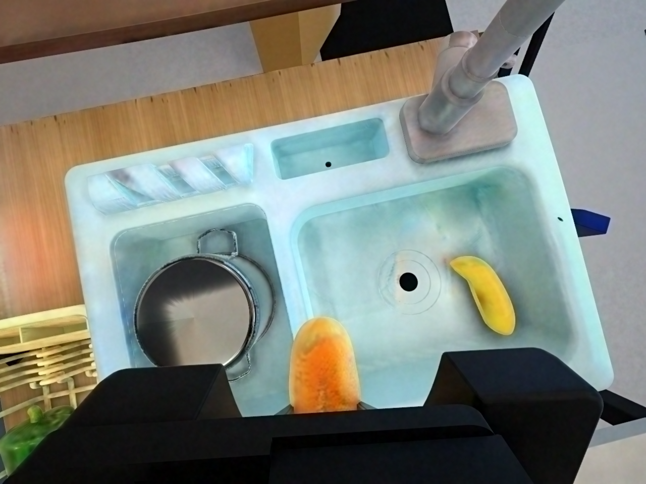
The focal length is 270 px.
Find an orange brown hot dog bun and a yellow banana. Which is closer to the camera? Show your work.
Orange brown hot dog bun: at (315, 341), depth ≈ 13.1 cm
Yellow banana: at (474, 268), depth ≈ 24.5 cm
Compare the depths: 13.1 < 24.5
Closer: orange brown hot dog bun
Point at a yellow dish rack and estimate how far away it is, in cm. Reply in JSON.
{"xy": [63, 324], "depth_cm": 25.9}
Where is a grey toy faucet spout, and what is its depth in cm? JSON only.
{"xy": [509, 29], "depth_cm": 12.1}
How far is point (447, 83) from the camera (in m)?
0.17
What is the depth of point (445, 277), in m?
0.27
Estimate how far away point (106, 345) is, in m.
0.20
